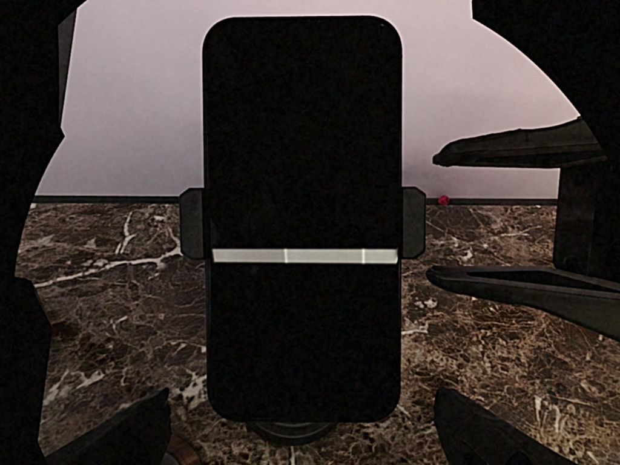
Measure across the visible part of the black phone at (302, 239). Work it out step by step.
Actual size ~ 14.6 cm
Opposite edges: (302, 15), (302, 422)
Apparent size = 422 - 15 = 407 px
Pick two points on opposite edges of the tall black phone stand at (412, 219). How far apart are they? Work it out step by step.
Actual size ~ 2.5 cm
Opposite edges: (412, 259), (413, 186)
Apparent size = sqrt((413 - 412)**2 + (259 - 186)**2) = 73 px
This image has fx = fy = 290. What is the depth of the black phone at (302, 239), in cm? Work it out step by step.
Distance = focal length * actual size / apparent size = 290 * 14.6 / 407 = 10.4 cm
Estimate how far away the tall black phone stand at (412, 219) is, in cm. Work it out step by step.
Distance = focal length * actual size / apparent size = 290 * 2.5 / 73 = 9.9 cm
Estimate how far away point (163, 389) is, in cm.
8.9
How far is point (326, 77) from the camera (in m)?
0.10
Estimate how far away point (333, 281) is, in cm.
10.4
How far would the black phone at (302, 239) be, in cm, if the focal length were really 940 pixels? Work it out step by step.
Distance = focal length * actual size / apparent size = 940 * 14.6 / 407 = 33.7 cm
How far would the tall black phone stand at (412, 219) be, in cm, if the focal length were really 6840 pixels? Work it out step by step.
Distance = focal length * actual size / apparent size = 6840 * 2.5 / 73 = 234.2 cm
